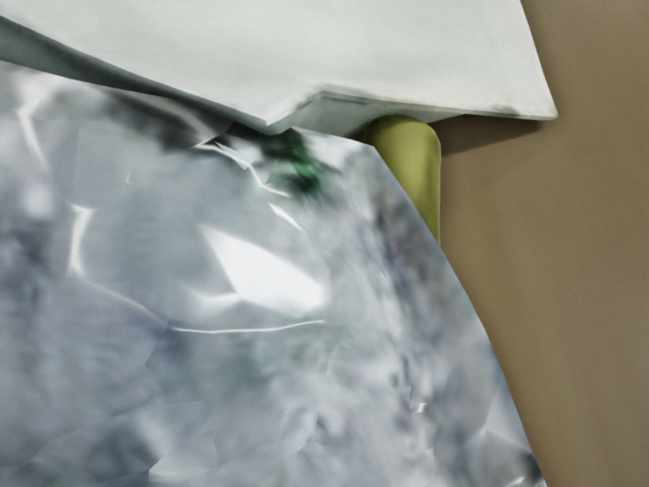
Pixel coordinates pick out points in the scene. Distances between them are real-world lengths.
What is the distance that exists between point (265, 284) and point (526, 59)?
0.371 ft

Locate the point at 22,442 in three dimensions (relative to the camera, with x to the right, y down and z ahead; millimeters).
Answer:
(-41, 27, 74)

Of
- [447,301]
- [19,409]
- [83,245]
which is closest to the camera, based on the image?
[19,409]

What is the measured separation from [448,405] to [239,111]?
2.96 inches

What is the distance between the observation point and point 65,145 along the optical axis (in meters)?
0.11

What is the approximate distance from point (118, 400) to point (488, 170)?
12.3 cm

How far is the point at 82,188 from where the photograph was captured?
0.11 meters

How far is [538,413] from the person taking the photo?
0.14m

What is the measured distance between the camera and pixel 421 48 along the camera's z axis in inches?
6.28

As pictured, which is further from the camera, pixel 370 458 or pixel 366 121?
pixel 366 121

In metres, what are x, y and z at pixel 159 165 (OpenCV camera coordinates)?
(-0.035, -0.017, 0.115)

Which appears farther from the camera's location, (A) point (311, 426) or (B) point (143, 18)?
(B) point (143, 18)

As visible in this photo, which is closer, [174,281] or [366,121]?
[174,281]

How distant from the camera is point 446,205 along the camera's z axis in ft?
0.54

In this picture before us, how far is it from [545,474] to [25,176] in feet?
0.43

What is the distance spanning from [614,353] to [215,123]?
0.372 feet

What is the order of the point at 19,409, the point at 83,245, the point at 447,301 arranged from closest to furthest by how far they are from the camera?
the point at 19,409, the point at 83,245, the point at 447,301

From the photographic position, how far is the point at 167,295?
106 millimetres

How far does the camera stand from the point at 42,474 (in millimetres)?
71

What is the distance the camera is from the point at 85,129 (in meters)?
0.11

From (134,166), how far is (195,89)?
0.02 m

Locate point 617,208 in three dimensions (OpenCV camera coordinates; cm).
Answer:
(8.2, -1.0, 15.2)

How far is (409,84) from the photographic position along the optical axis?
0.485ft
